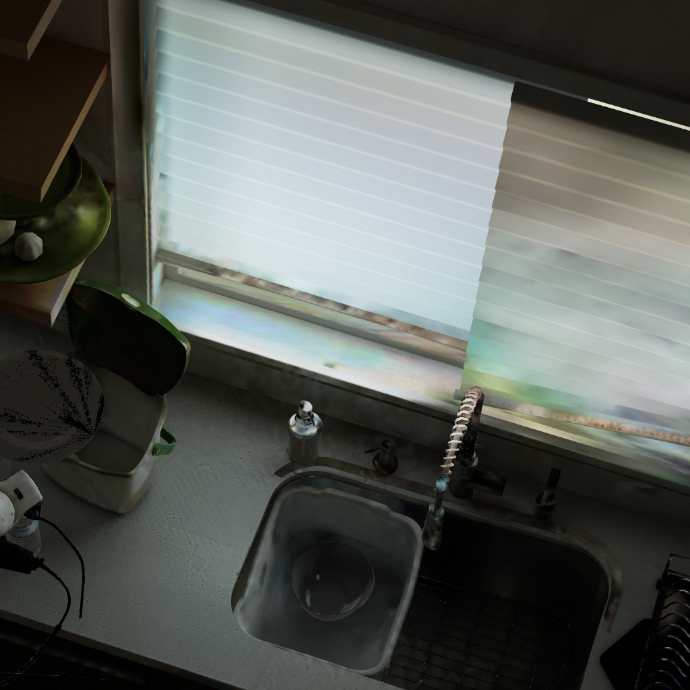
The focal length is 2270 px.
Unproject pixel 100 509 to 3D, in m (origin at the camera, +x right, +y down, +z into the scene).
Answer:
(-0.476, 0.319, 4.409)

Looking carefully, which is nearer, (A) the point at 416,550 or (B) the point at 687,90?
(B) the point at 687,90

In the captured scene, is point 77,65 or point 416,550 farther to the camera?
point 416,550

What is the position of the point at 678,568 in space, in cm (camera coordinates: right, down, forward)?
(64.7, 43.4, 440.6)

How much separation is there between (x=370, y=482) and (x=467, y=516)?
201mm

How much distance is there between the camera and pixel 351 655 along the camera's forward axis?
450.8 cm

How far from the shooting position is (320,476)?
4502mm

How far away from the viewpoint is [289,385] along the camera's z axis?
177.94 inches

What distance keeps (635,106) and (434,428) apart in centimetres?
109.7

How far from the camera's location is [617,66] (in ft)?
11.59

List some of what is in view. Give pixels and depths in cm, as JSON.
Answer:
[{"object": "soap dispenser", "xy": [302, 442], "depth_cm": 440.0}, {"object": "off-white fluted ornament", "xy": [29, 246], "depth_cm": 391.0}, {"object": "wire grid", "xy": [571, 640], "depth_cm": 454.8}]

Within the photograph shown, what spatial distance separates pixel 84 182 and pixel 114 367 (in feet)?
1.39

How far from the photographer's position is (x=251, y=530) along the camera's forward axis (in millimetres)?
4401

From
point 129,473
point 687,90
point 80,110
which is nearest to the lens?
point 687,90

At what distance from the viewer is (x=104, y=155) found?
163.28 inches

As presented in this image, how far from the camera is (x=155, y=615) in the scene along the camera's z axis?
14.059 feet

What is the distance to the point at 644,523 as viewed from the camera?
4460 mm

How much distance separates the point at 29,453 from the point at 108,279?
5.897 feet
